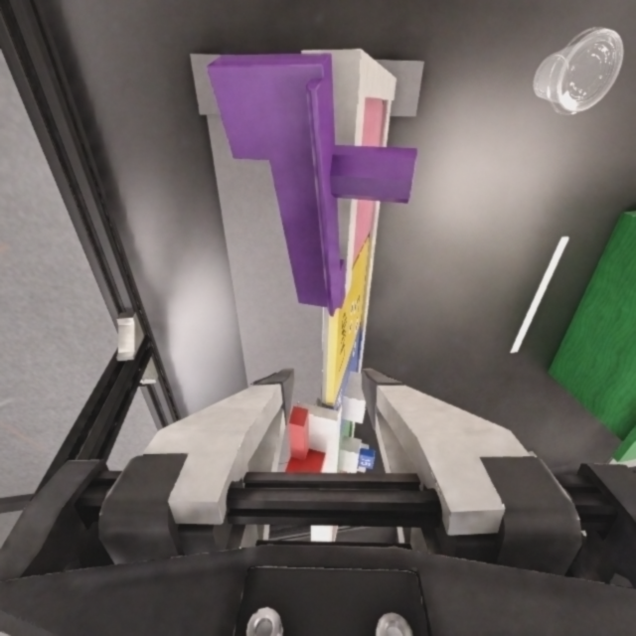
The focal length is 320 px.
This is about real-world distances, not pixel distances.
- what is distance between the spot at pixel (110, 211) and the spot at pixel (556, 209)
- roughly 0.383m
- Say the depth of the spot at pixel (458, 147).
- roughly 0.258m
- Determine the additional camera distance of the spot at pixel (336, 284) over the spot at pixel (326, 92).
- roughly 0.050m
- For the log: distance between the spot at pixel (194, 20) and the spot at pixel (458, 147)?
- roughly 0.202m
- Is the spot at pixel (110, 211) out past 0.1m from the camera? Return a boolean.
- true
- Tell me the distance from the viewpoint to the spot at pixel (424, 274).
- roughly 0.319m
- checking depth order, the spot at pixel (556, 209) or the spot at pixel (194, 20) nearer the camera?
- the spot at pixel (194, 20)
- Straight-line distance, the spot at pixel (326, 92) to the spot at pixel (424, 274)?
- roughly 0.267m
